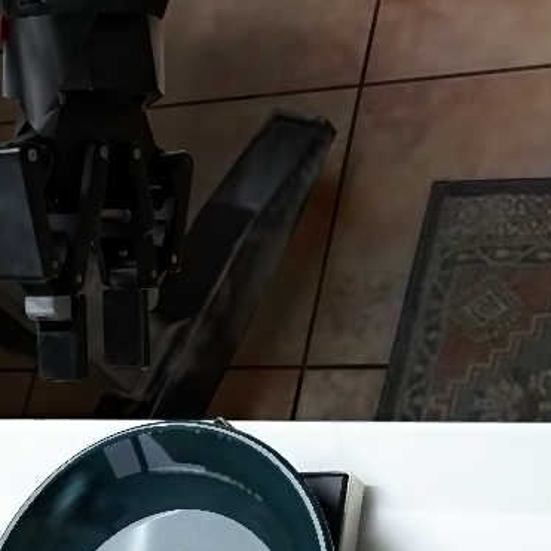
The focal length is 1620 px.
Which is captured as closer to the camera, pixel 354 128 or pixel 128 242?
pixel 128 242

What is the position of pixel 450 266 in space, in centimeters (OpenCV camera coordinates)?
(17.9, -0.9, 165.6)

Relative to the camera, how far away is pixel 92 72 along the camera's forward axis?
2.261 feet

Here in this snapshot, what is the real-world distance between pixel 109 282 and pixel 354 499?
0.904 feet

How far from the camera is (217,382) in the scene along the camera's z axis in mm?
1643

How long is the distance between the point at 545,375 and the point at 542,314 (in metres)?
0.066

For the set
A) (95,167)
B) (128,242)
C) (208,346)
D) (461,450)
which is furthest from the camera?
(208,346)

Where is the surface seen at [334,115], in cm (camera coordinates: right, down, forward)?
(6.7, -18.1, 183.2)

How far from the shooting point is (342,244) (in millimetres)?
1741

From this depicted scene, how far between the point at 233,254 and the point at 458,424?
1116mm

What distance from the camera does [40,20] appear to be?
2.272 feet

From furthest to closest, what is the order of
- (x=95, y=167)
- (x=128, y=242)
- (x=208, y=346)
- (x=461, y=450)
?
(x=208, y=346) > (x=128, y=242) > (x=95, y=167) > (x=461, y=450)

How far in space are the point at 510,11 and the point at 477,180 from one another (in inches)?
8.59

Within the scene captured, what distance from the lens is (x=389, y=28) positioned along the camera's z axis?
6.086ft

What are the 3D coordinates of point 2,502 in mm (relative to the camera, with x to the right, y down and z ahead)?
(-98, 82, 579)

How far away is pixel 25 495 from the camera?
576mm

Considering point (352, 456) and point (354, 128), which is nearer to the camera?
point (352, 456)

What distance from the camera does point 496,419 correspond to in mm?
1549

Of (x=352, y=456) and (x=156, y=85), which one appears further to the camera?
(x=156, y=85)

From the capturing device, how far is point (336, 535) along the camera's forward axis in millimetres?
496

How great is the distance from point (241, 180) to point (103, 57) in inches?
39.05

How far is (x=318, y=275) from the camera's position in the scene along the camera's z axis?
1736mm

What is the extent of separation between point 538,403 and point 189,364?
342 millimetres
